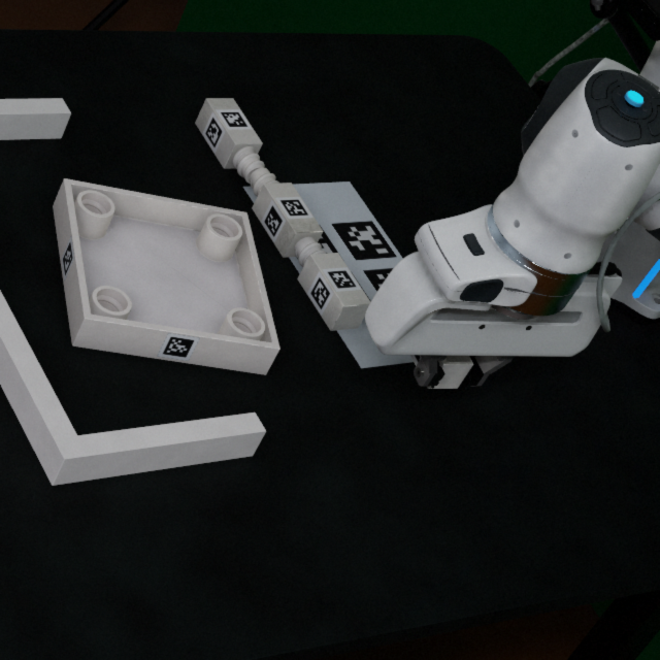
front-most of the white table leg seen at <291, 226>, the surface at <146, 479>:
the surface at <146, 479>
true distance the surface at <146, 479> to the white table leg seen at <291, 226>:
0.3 m
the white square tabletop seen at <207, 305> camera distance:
1.6 m
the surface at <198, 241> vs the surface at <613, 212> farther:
the surface at <198, 241>
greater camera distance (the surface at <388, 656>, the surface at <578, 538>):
the surface at <388, 656>
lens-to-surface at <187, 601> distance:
1.3 m
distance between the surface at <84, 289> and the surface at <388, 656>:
1.1 m
